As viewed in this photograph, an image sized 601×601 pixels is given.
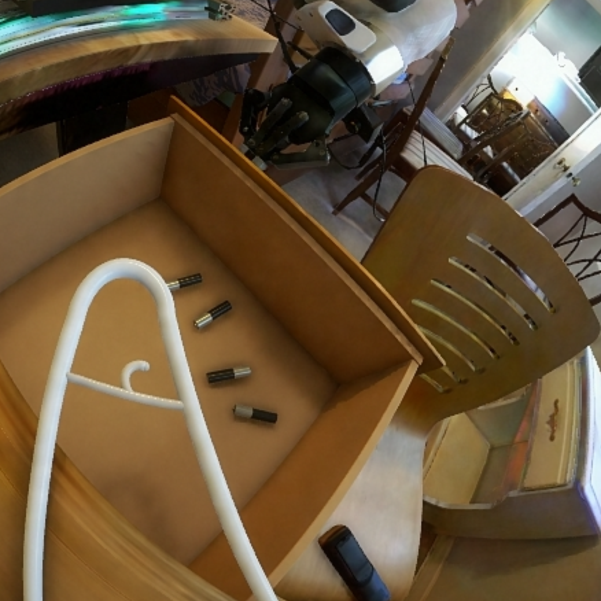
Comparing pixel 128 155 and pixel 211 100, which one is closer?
pixel 128 155

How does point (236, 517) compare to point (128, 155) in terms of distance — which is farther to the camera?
point (128, 155)

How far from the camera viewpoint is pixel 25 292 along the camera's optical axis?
223 millimetres

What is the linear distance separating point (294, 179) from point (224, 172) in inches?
49.17

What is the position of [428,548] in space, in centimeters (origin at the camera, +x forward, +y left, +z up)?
(93.1, -53.3, -98.0)

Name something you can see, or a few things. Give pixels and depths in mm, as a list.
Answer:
- remote control (347,557): 404 mm
- white hanger (66,340): 99 mm

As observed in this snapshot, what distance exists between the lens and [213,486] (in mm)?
103

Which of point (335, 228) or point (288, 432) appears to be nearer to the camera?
point (288, 432)

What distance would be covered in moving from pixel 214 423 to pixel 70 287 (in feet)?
0.63

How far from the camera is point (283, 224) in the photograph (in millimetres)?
258

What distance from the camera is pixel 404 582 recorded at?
0.42 metres

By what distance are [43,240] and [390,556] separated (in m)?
0.71

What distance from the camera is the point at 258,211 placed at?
10.43 inches

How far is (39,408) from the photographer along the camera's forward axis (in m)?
0.20

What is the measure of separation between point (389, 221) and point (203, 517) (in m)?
0.34

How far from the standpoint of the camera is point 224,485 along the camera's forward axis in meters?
0.10

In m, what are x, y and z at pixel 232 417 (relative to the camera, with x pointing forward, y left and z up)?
(0.280, 0.062, -0.110)

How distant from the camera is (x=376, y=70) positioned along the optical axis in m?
0.26
